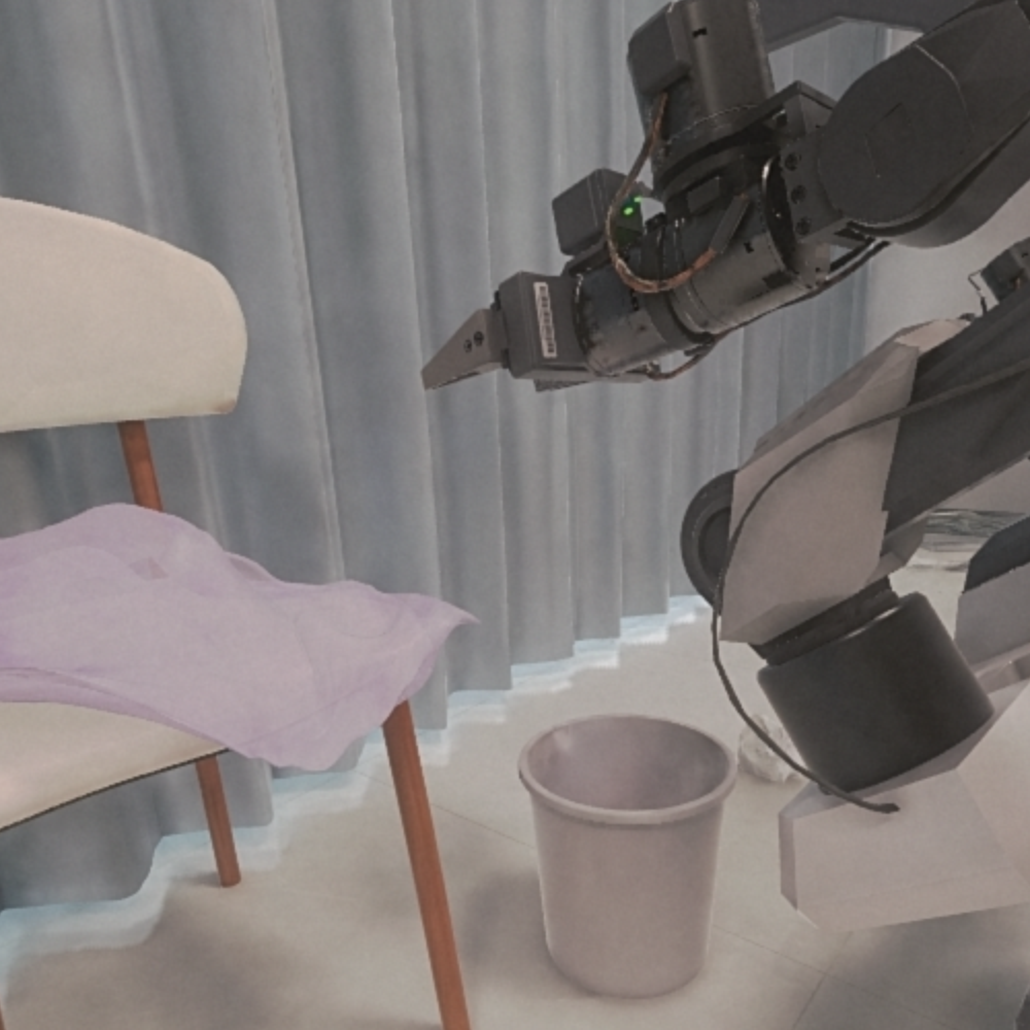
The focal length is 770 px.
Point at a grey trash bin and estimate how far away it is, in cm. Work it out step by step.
Location: (627, 899)
Edges: (627, 713), (627, 998)
Apparent size = 998 - 713 = 285 px
Real size: about 30.9 cm
Depth = focal length * real size / apparent size = 770 * 30.9 / 285 = 83.5 cm
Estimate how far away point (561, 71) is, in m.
1.423
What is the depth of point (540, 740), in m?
0.881
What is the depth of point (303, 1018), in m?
0.814
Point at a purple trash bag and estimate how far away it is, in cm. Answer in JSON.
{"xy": [270, 656], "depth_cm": 53.1}
